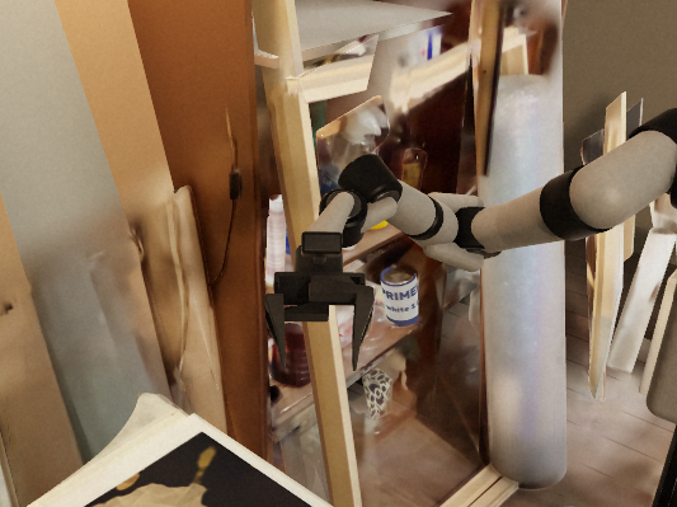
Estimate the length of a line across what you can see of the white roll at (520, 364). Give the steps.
Actual size ≈ 18.4 cm
Endpoints: (485, 365), (565, 364)
Size in the image = √((565 − 485)² + (365 − 364)²) = 80 px
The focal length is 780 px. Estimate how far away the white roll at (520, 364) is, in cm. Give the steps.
Depth = focal length × actual size ÷ size in the image = 780 × 18.4 ÷ 80 = 179.4 cm
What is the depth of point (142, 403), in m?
0.77
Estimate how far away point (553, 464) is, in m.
1.88
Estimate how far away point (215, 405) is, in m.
1.58
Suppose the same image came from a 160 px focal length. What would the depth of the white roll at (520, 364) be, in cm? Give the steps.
Depth = focal length × actual size ÷ size in the image = 160 × 18.4 ÷ 80 = 36.8 cm
